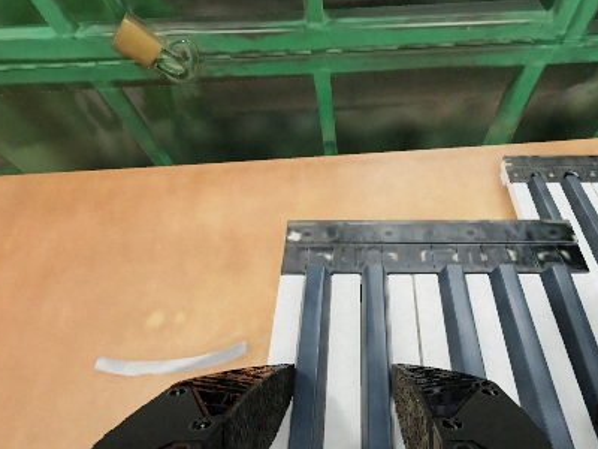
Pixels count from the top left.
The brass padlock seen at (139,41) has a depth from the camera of 35.2 centimeters.
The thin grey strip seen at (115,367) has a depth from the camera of 27.1 centimeters.
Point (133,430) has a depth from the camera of 8.0 centimeters.
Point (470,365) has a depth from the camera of 12.6 centimeters.
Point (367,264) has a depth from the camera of 17.7 centimeters.
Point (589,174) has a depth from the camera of 26.9 centimeters.
